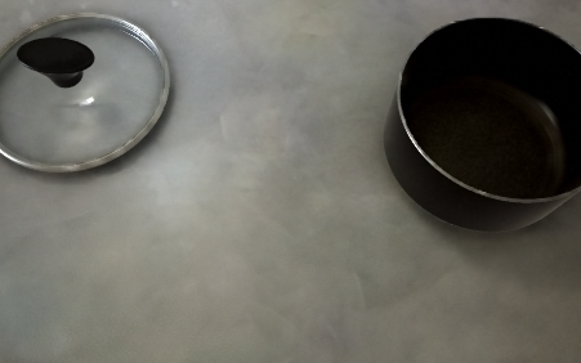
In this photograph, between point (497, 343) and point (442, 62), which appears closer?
point (497, 343)

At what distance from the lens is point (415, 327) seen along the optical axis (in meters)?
0.402

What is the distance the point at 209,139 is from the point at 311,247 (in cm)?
13.4

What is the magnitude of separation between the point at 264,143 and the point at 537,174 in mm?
238

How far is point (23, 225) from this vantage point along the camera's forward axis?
430 millimetres

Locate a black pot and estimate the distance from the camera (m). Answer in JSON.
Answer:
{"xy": [496, 97], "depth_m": 0.484}

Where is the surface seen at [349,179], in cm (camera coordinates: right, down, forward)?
(5.1, -0.2, 45.2)

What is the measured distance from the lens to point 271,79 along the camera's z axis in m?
0.494

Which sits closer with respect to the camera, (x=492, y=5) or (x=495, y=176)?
(x=495, y=176)

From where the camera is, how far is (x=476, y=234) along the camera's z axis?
43.3 cm

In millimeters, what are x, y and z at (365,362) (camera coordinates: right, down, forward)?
(56, 135, 391)

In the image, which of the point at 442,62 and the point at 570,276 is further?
the point at 442,62

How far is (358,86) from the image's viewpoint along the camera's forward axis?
1.613 feet

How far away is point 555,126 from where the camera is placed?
465 mm

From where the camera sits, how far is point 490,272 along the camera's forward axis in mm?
421

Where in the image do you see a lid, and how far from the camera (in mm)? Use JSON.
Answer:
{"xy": [56, 83], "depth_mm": 443}

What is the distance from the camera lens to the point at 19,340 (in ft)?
1.290

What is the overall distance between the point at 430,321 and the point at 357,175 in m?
0.133

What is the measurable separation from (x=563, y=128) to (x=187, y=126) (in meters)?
0.331
